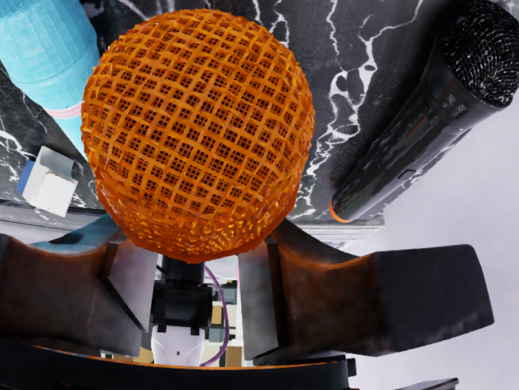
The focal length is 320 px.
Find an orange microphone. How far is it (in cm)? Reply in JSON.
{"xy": [202, 107], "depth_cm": 4.6}
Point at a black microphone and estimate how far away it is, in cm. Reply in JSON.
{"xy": [456, 77], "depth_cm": 10.8}
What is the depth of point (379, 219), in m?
0.425
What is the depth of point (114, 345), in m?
0.075
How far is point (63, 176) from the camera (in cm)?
23.4
